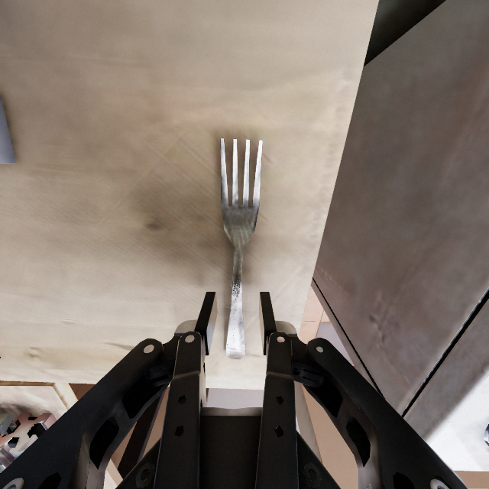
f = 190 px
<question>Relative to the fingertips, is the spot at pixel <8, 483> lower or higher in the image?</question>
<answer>lower</answer>
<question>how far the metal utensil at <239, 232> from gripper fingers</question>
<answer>about 2.1 inches</answer>
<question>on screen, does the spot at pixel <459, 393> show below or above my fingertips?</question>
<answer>below</answer>
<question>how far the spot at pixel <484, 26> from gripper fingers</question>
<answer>about 16.1 inches</answer>
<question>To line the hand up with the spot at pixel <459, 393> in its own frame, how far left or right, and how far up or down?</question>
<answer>right by 10.1 inches and down by 5.9 inches</answer>
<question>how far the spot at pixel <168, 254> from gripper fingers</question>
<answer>about 2.6 inches</answer>
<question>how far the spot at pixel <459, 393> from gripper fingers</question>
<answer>about 11.8 inches</answer>
